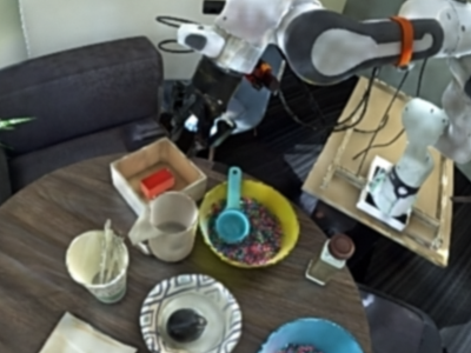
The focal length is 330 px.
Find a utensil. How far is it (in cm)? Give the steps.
Position in the image: (231, 231)
Edge pixels: (232, 167), (232, 243)
Size in the image = 243 - 167 = 76 px
Physical size ≈ 13.9 cm
Distance from the camera = focal length * physical size / size in the image = 330 * 13.9 / 76 = 60.4 cm
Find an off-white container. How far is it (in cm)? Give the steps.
Position in the image: (176, 227)
Edge pixels: (143, 209), (193, 242)
Size in the image = sqrt((193 - 143)^2 + (242 - 209)^2) = 60 px
Physical size ≈ 9.6 cm
Distance from the camera = focal length * physical size / size in the image = 330 * 9.6 / 60 = 52.8 cm
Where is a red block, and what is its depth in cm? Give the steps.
Position in the image: (150, 190)
Edge pixels: (142, 190), (172, 175)
Size in the image = sqrt((172 - 142)^2 + (190 - 175)^2) = 34 px
Physical size ≈ 6.6 cm
Distance from the camera = focal length * physical size / size in the image = 330 * 6.6 / 34 = 64.1 cm
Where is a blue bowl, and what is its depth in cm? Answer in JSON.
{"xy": [292, 333], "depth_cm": 44.6}
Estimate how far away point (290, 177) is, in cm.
212.2
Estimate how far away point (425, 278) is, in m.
1.709
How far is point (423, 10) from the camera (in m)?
0.396
